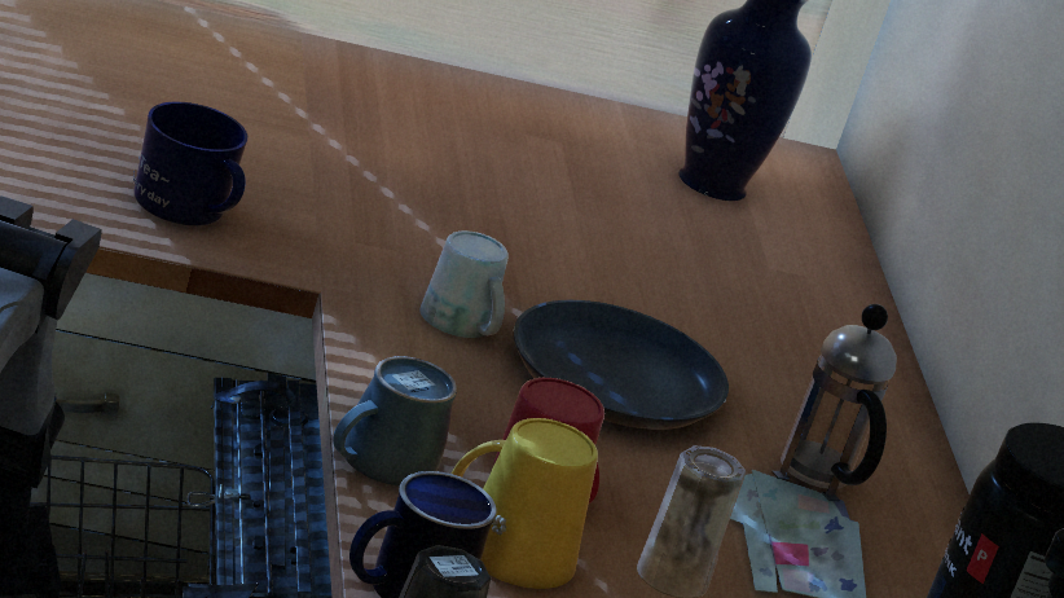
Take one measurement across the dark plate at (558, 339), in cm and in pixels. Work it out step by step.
Actual size ≈ 21.3 cm
Opposite edges: (521, 314), (715, 411)
Size in pixels = sqrt((715 - 521)^2 + (411 - 314)^2) = 217 px
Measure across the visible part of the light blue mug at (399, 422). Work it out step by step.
Actual size ≈ 11.9 cm
Opposite edges: (371, 478), (430, 362)
Size in pixels = sqrt((430 - 371)^2 + (478 - 362)^2) = 130 px
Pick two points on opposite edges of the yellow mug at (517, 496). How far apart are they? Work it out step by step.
Actual size ≈ 14.4 cm
Opposite edges: (501, 580), (534, 418)
Size in pixels = sqrt((534 - 501)^2 + (580 - 418)^2) = 165 px
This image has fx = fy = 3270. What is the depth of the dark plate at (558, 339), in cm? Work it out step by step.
Distance = focal length * actual size / size in pixels = 3270 * 21.3 / 217 = 321.0 cm
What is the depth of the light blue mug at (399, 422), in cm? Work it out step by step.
Distance = focal length * actual size / size in pixels = 3270 * 11.9 / 130 = 299.3 cm
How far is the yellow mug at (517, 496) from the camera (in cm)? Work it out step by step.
Distance = focal length * actual size / size in pixels = 3270 * 14.4 / 165 = 285.4 cm
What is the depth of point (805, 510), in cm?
306.0
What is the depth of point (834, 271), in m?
3.528
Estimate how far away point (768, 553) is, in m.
2.973
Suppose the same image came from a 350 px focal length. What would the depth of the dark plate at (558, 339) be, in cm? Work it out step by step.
Distance = focal length * actual size / size in pixels = 350 * 21.3 / 217 = 34.4 cm
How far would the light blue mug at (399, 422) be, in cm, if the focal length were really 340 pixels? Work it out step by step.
Distance = focal length * actual size / size in pixels = 340 * 11.9 / 130 = 31.1 cm
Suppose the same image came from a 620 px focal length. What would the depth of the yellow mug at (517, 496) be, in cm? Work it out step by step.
Distance = focal length * actual size / size in pixels = 620 * 14.4 / 165 = 54.1 cm
